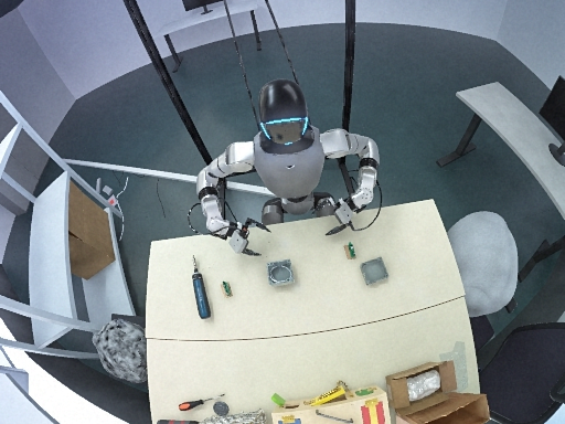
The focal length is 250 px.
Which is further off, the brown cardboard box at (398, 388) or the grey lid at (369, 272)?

the grey lid

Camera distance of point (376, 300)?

0.73 meters

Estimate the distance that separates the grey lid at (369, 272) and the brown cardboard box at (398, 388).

0.39 meters

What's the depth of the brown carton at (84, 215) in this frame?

1.41 meters

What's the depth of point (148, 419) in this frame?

0.84 meters

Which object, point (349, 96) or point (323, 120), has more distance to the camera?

point (323, 120)

